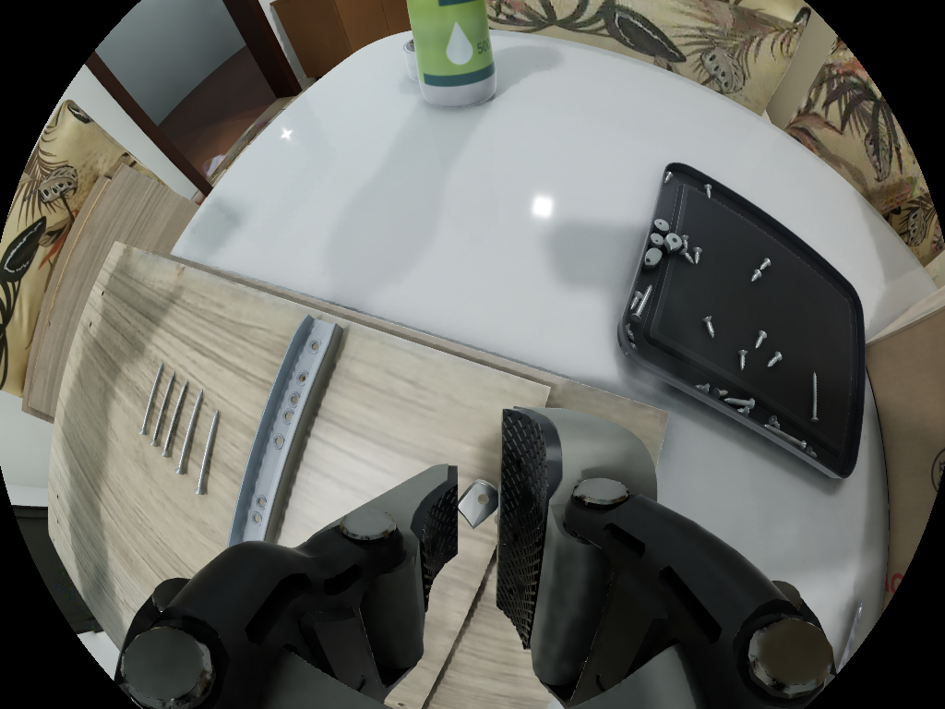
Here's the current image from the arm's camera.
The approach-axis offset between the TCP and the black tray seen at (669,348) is 6.5 cm.
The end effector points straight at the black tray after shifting 10.3 cm right and 3.5 cm up.
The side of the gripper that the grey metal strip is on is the left.
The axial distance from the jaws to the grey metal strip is 3.3 cm.
